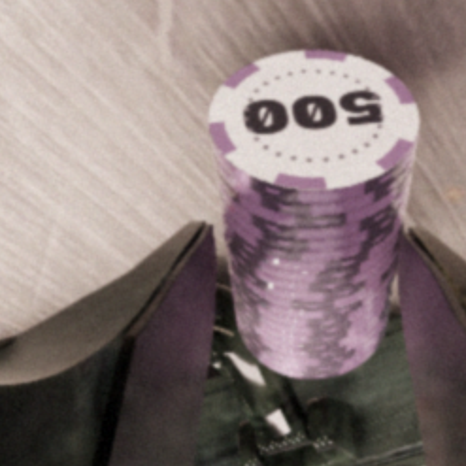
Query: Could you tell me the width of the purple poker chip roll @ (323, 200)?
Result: 3.6 centimetres
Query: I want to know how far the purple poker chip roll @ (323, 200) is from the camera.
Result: 11.4 centimetres
